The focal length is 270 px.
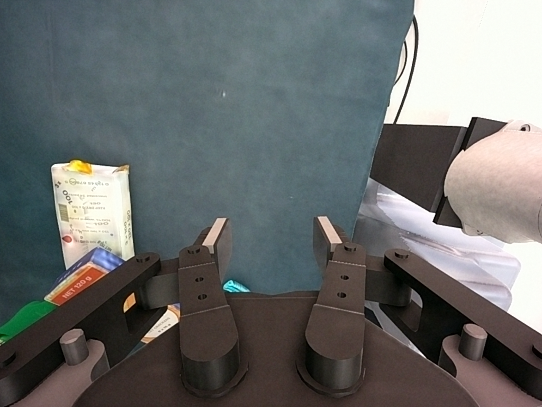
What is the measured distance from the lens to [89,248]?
407 mm

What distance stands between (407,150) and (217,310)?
0.581 metres

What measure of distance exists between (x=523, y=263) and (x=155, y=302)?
1.775 metres

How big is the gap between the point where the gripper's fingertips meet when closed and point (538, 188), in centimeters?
32.9

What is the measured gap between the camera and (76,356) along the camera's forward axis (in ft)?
0.225

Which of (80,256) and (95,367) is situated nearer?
(95,367)

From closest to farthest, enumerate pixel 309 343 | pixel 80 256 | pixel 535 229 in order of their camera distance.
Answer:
pixel 309 343 < pixel 535 229 < pixel 80 256

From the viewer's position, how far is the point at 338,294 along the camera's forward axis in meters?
0.076

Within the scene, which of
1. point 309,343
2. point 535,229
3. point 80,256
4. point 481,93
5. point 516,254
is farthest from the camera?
point 516,254

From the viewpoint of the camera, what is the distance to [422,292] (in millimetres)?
87

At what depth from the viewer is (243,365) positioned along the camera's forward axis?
59 millimetres

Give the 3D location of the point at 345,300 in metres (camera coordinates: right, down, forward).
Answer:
(0.020, 0.026, 0.072)

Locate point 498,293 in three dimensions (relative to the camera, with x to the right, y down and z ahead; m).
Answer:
(0.392, 0.155, 0.466)

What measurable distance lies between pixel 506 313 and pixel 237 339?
0.239ft

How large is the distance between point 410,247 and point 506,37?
40.81 inches

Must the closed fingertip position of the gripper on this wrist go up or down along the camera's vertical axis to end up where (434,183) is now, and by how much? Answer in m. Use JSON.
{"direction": "up", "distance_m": 0.052}

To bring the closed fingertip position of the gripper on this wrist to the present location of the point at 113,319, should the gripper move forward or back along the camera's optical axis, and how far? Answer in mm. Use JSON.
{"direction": "back", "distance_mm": 68}

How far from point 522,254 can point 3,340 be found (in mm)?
1841

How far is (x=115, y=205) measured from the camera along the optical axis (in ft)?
1.285

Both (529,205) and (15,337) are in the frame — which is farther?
(529,205)

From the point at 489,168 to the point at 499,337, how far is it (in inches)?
15.32

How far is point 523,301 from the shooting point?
1380 millimetres

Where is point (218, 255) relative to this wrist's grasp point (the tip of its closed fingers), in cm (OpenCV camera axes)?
(-2.4, 0.5, -3.0)

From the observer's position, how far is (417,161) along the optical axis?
508 mm

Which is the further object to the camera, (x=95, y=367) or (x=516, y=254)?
(x=516, y=254)

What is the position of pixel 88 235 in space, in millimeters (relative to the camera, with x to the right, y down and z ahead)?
(-271, 47, 401)

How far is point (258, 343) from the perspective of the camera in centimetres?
6.7
